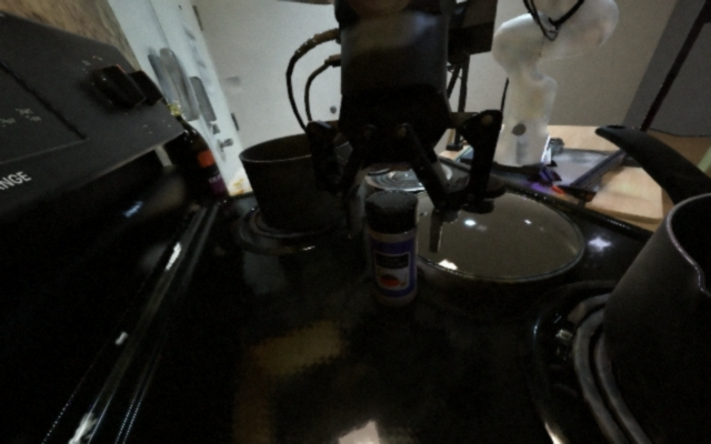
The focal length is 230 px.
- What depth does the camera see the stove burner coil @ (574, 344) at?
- Its depth is about 174 millimeters.
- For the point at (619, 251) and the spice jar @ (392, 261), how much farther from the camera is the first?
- 60 millimeters farther.
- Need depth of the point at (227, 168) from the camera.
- 1223 millimeters or so.
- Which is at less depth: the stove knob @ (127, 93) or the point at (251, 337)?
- The nearer one is the point at (251, 337).
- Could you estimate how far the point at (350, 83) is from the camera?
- Maybe 147 millimeters.
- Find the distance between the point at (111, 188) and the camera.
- I'd estimate 315 millimeters.
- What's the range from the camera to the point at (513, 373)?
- Around 172 millimeters.
